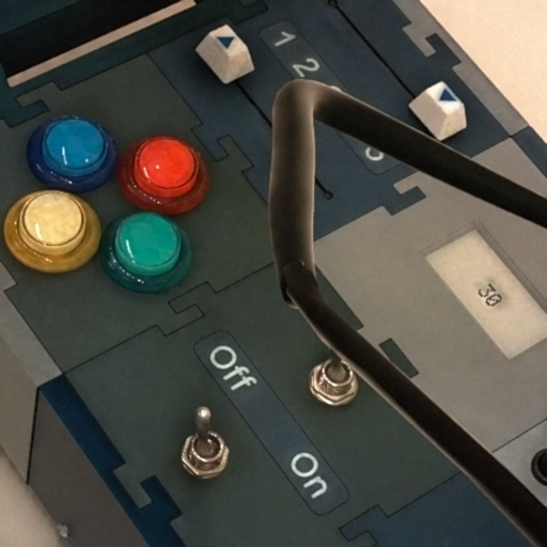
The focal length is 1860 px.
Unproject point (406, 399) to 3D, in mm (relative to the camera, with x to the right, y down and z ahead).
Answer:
(23, 21, 316)

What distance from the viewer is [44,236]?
641mm

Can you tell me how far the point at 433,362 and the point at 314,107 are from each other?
208mm

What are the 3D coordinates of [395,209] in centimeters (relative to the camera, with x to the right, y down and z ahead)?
(4.5, -2.3, 68.2)

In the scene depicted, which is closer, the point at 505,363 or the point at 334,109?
the point at 334,109

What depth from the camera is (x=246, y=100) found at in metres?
0.698

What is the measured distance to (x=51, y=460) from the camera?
2.118 ft

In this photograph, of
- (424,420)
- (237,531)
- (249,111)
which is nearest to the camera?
(424,420)

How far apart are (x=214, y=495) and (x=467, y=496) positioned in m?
0.086

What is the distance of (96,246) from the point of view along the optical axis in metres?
0.651

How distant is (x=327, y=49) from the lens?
71.7cm

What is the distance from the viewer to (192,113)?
0.690 m

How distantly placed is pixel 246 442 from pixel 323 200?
105 millimetres

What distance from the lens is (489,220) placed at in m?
0.687

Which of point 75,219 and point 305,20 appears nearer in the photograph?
point 75,219

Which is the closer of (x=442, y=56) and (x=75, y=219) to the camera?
(x=75, y=219)

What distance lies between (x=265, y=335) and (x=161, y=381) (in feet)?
0.135

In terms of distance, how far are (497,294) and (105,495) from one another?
163 mm

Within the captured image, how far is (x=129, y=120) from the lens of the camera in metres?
0.684

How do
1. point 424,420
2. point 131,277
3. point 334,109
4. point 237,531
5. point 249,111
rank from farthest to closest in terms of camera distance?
point 249,111 > point 131,277 > point 237,531 > point 334,109 > point 424,420

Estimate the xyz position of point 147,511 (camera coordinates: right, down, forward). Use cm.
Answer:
(-4.1, 7.7, 60.4)

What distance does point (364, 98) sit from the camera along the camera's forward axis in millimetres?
707

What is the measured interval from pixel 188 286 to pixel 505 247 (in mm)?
120
